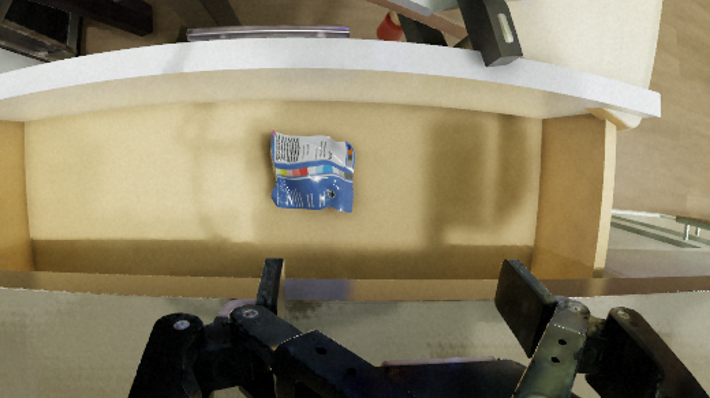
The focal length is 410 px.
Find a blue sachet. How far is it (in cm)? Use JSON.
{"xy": [298, 160], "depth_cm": 35.0}
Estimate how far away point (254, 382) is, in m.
0.12
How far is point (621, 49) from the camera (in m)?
0.23
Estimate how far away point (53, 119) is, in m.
0.35
